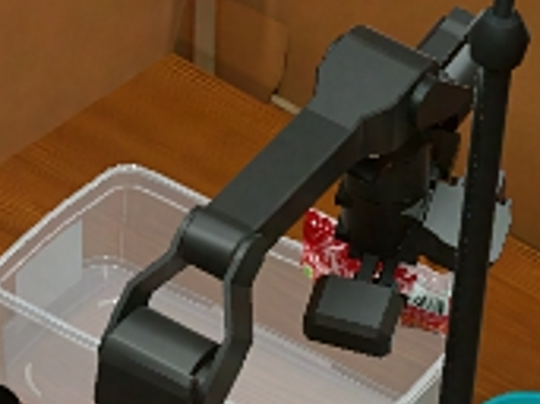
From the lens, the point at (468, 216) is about 349 centimetres away.
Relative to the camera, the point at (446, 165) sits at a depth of 412 centimetres.
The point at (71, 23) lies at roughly 462 centimetres from the camera.
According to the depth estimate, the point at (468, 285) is 352 centimetres from the camera.
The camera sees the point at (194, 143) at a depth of 468 centimetres.
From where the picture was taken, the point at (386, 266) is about 408 centimetres away.
